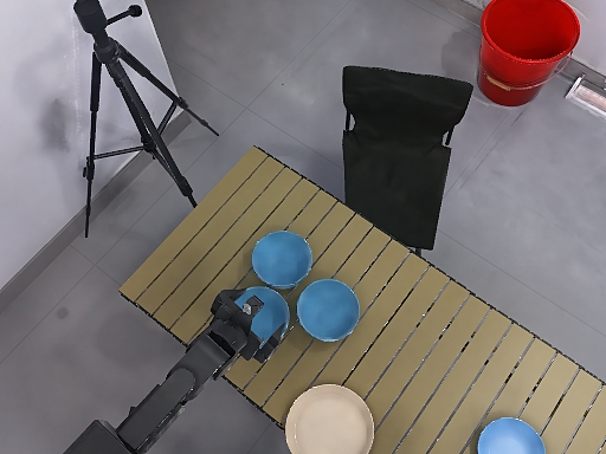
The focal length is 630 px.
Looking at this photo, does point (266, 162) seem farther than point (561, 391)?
Yes

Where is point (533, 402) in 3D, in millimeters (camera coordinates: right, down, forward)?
(488, 373, 1346)

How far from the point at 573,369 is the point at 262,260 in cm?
72.6

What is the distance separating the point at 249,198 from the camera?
1.58m

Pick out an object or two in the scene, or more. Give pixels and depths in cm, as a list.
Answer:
- blue bowl (336, 313): 144.3 cm

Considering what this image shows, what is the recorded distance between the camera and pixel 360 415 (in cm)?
134.7

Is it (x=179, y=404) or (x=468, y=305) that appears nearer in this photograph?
(x=179, y=404)

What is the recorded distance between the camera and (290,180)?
1.60 meters

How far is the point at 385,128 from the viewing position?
1842 mm

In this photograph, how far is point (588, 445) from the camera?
1.30 meters

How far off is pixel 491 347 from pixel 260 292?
524 millimetres

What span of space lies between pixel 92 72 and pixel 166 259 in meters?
0.46

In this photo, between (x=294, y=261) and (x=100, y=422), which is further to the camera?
(x=294, y=261)

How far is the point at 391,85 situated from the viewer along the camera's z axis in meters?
1.69

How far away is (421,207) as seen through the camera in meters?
1.76

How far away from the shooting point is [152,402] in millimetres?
1042

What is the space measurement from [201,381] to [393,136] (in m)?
1.04

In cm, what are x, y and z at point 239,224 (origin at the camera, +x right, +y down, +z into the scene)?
(-15.5, -0.7, 155.5)
